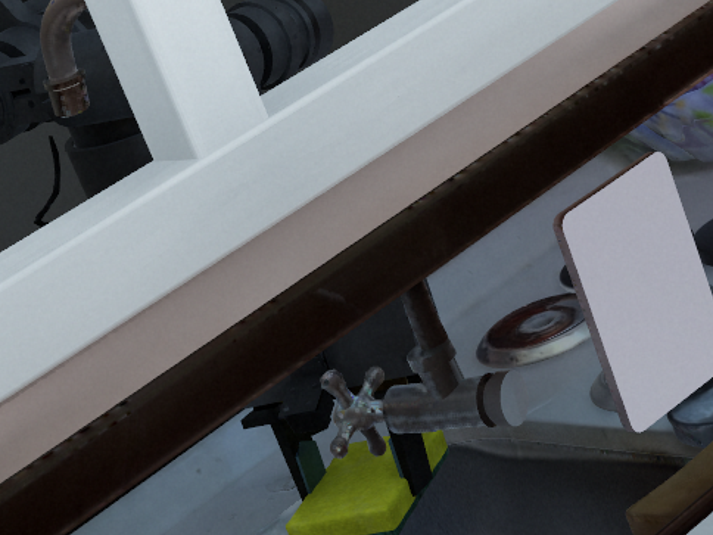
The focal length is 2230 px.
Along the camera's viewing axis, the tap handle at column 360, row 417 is 1.11 m out.
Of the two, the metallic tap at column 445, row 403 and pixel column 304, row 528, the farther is pixel column 304, row 528.
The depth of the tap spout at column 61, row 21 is 1.13 m.
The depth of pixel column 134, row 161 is 2.01 m.
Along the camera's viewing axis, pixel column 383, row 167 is 0.93 m out.
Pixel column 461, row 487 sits 1.62 m from the camera.
